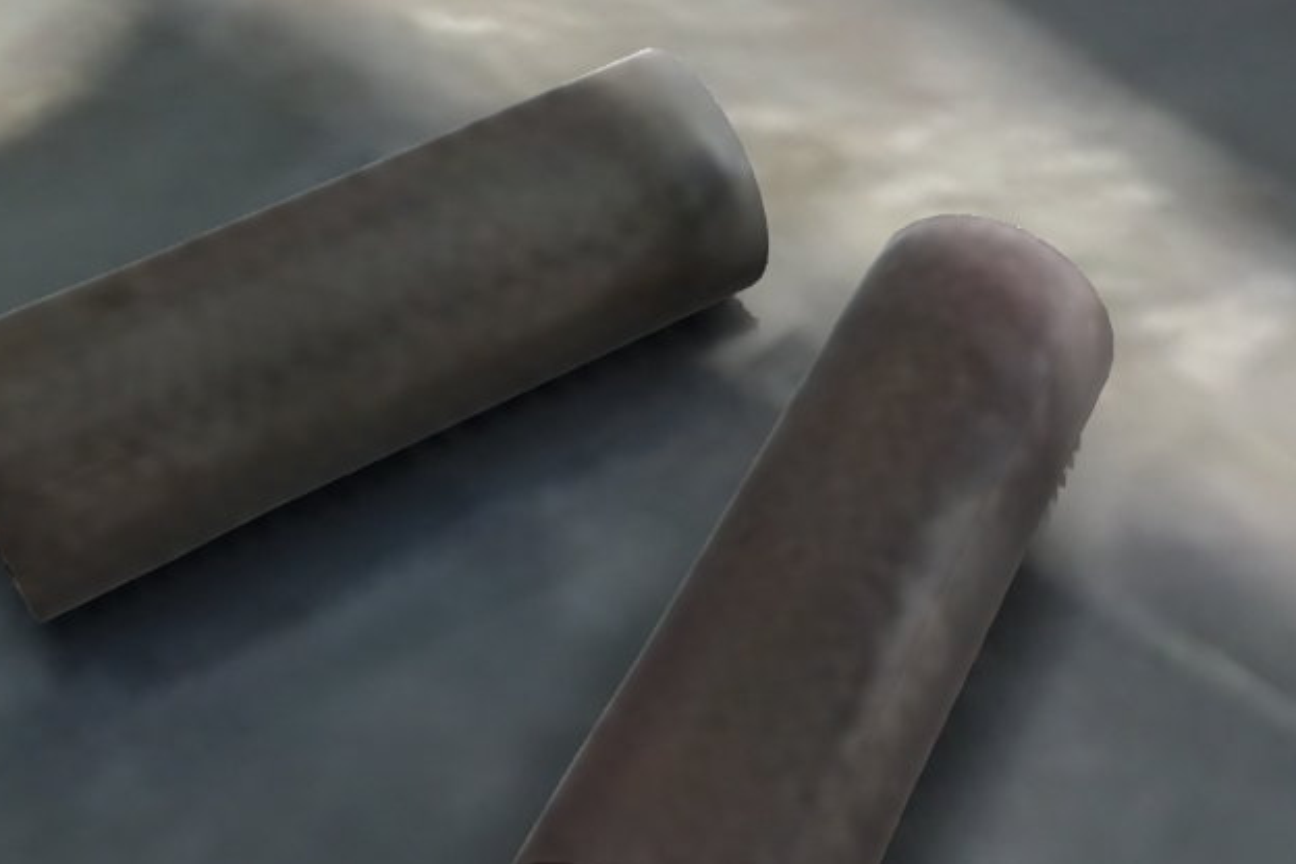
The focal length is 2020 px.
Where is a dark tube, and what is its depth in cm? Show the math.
Location: (885, 586)
Endpoints: (694, 561), (958, 693)
Span in the image = √((958 - 694)² + (693 - 561)²) = 295 px
Physical span ≈ 2.5 cm
Depth = focal length × physical span / span in the image = 2020 × 2.5 / 295 = 17.1 cm
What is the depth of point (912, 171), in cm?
23.5
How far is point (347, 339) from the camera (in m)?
0.190
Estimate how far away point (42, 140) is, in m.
0.242
